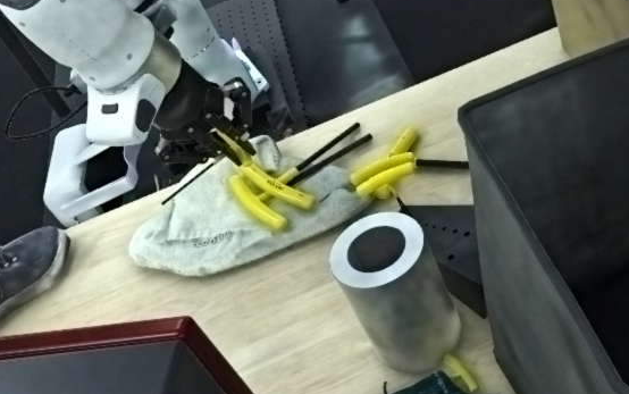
dist the yellow handled wrench at 265,182 to the surface at 517,145 = 18.9 inches
farthest of the surface at 517,145 and the surface at 424,119 = The surface at 424,119
depth to the yellow handled wrench at 265,182 = 46.2 inches
farther target (the surface at 300,217, the surface at 316,57) = The surface at 316,57
est. distance the surface at 316,57 to the surface at 304,375 = 33.2 inches
